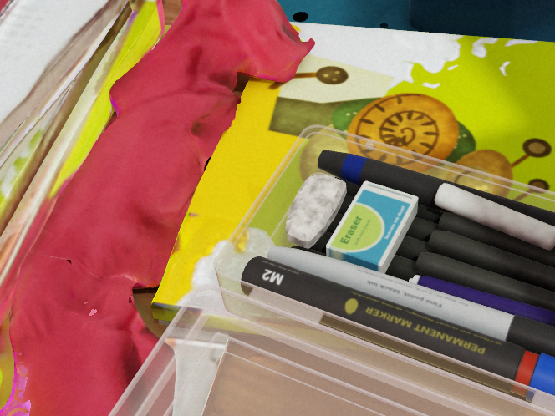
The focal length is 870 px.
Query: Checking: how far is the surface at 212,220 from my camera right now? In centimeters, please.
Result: About 35.0 centimetres
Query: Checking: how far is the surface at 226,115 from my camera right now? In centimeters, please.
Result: About 38.9 centimetres
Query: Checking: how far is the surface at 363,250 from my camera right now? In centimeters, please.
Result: About 30.9 centimetres
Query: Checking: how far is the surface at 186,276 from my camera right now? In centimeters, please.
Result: About 33.2 centimetres
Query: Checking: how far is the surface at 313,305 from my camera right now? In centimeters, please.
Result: About 29.1 centimetres
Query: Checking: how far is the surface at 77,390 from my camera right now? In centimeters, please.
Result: About 28.8 centimetres
